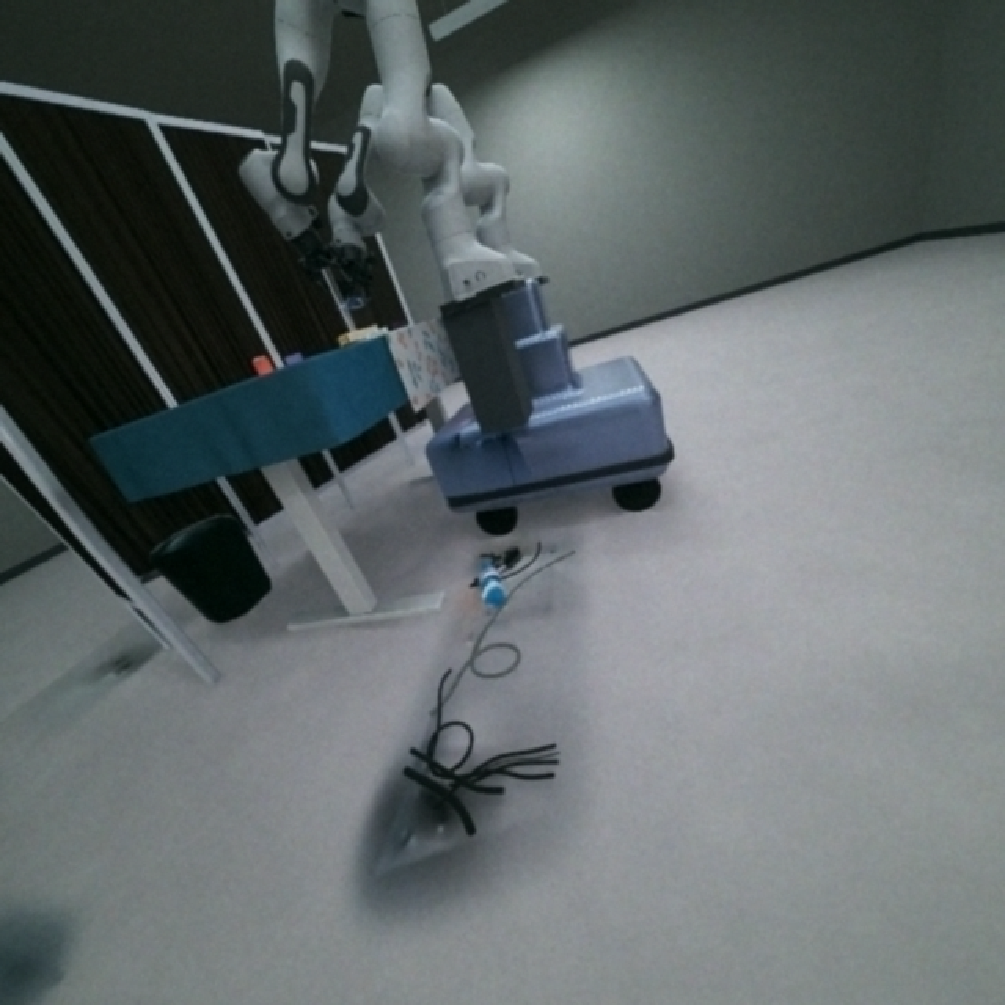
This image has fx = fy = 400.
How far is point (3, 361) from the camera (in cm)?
121.0
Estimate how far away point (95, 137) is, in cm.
140.0
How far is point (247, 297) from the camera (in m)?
1.814
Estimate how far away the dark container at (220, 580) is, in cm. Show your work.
Real size ≈ 36.8 cm
Opposite edges: (186, 529), (237, 616)
Apparent size = sqrt((237 - 186)^2 + (616 - 529)^2) = 101 px
Distance from the camera = focal length * real size / apparent size = 400 * 36.8 / 101 = 145.7 cm
